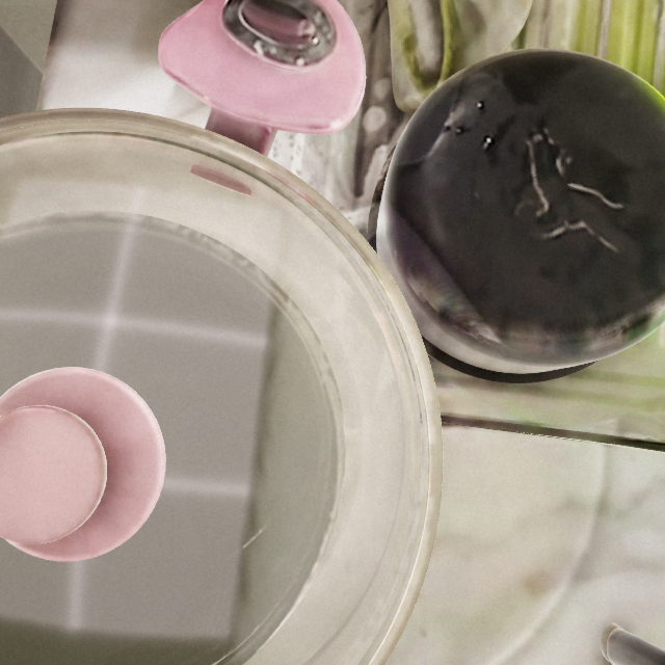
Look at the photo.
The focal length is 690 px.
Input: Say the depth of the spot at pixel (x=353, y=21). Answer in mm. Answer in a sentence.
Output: Relative to the camera, the spot at pixel (x=353, y=21) sits at a depth of 411 millimetres.
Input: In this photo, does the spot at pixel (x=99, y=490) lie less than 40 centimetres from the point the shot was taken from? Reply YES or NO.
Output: YES
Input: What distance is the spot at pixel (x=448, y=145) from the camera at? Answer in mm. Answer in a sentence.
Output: The distance between the lens and the spot at pixel (x=448, y=145) is 308 millimetres.
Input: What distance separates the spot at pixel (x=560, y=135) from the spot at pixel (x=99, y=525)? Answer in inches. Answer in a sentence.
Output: The direct distance between the spot at pixel (x=560, y=135) and the spot at pixel (x=99, y=525) works out to 9.7 inches.
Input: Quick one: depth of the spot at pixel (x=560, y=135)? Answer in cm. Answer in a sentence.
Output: The spot at pixel (x=560, y=135) sits 30.4 centimetres from the camera.
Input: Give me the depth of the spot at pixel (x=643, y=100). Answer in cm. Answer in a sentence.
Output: The spot at pixel (x=643, y=100) lies at roughly 31.0 centimetres from the camera.
